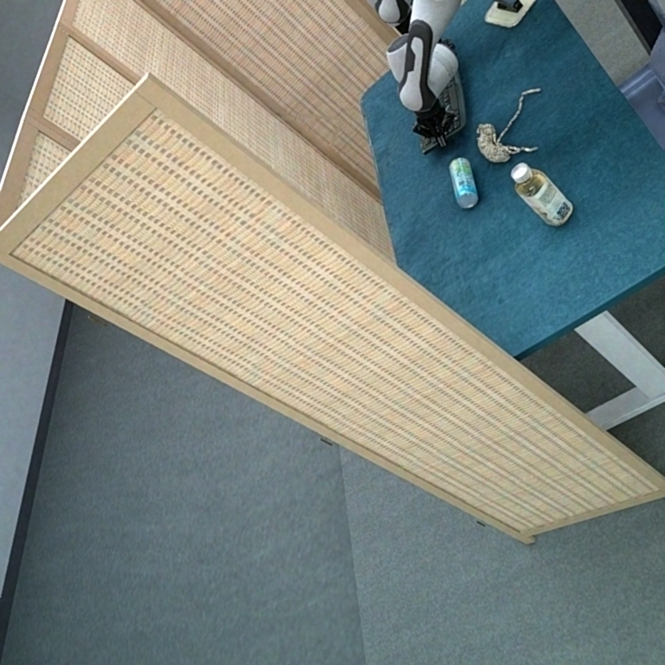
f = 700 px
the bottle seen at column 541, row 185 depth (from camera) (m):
1.56
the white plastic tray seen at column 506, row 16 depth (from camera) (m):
2.17
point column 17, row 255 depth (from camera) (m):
1.23
